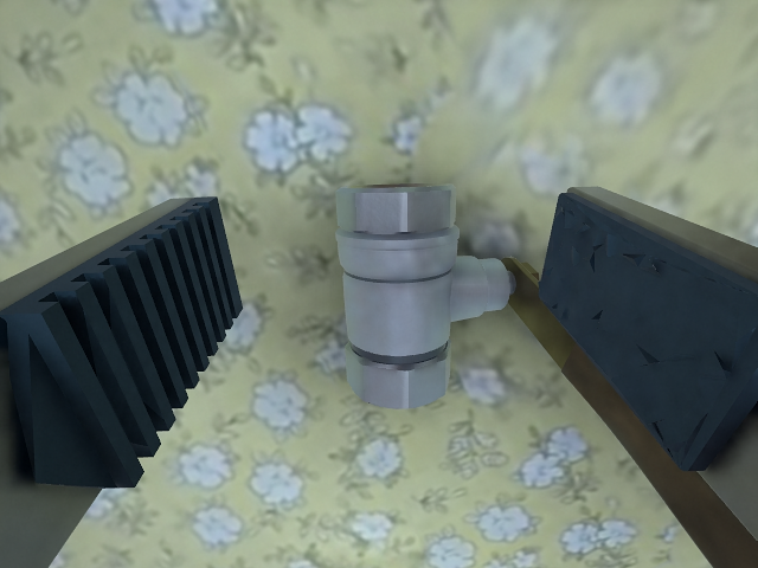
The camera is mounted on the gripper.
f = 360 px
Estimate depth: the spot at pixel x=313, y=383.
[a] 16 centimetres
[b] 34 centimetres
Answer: a
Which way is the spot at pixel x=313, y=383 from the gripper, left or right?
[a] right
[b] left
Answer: b
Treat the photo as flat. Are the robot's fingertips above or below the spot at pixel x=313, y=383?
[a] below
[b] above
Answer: b
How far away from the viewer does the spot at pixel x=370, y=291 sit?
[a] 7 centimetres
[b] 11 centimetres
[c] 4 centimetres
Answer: b
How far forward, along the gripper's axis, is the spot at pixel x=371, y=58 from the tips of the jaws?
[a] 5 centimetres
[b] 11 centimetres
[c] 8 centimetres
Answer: c
